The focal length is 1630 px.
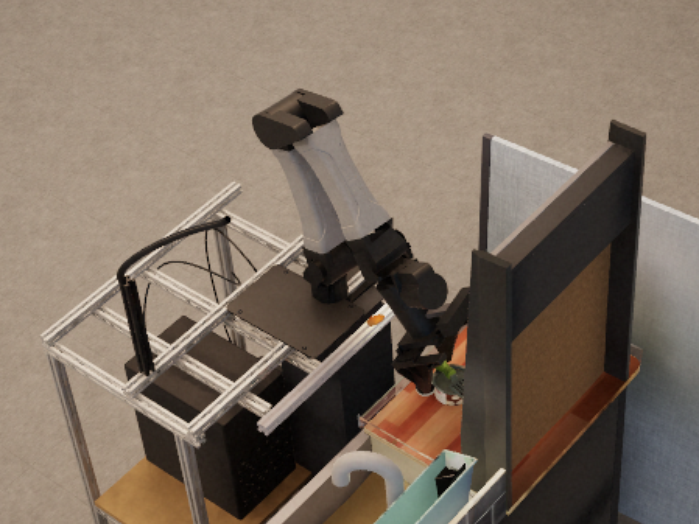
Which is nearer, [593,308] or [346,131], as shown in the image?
[593,308]

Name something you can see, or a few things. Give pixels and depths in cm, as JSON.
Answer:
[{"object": "tap spout", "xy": [351, 465], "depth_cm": 230.6}]

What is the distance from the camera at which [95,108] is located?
4.187 meters

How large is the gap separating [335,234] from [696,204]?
4.554 feet

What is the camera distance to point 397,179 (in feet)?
12.798

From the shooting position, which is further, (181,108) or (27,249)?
(181,108)

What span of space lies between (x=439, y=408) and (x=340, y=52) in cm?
181.0

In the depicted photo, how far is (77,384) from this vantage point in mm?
3484

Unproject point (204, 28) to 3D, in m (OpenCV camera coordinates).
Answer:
(-0.391, -0.631, 4.409)

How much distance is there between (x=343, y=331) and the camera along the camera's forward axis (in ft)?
8.842

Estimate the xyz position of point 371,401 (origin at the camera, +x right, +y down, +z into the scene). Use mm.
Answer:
(39, 249, 2900)

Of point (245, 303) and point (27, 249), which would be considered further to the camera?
point (27, 249)

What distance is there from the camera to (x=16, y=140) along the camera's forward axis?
4111mm

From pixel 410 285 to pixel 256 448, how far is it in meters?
0.555

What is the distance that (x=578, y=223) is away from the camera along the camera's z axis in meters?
2.304

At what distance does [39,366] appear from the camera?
353.2 centimetres

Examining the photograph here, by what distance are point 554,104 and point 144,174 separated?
1032 millimetres

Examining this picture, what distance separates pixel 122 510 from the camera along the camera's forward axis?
3.011 metres
